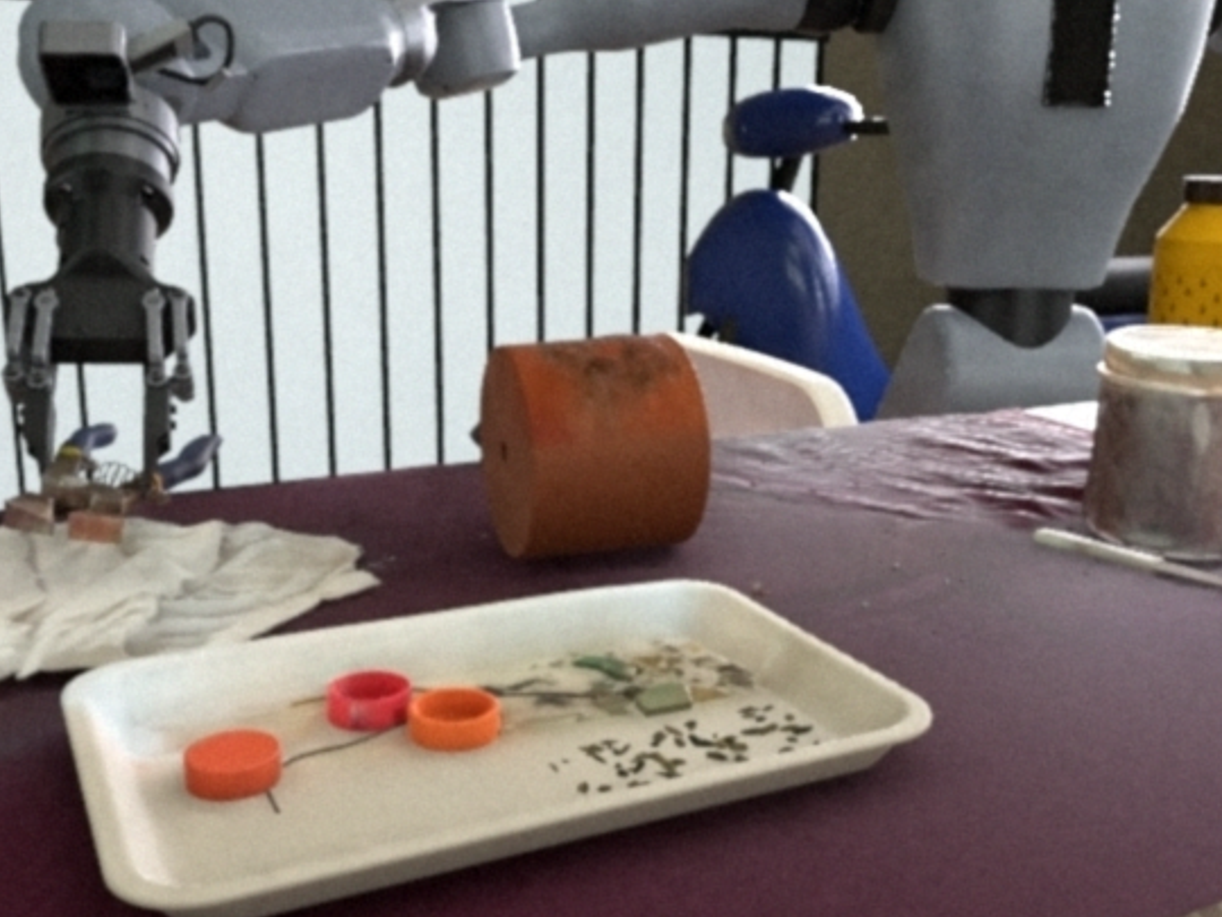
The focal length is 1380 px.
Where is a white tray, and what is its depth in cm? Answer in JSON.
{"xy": [342, 841], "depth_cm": 44.9}
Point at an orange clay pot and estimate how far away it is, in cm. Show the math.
Position in the image: (605, 465)
Edge pixels: (586, 337), (604, 549)
Size in pixels = √((604 − 586)² + (549 − 337)²) = 213 px
Actual size ≈ 11.3 cm
Depth = focal length × actual size / size in pixels = 1380 × 11.3 / 213 = 73.2 cm
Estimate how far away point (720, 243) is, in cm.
235.0
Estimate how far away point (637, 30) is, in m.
1.164
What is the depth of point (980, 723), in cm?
55.9
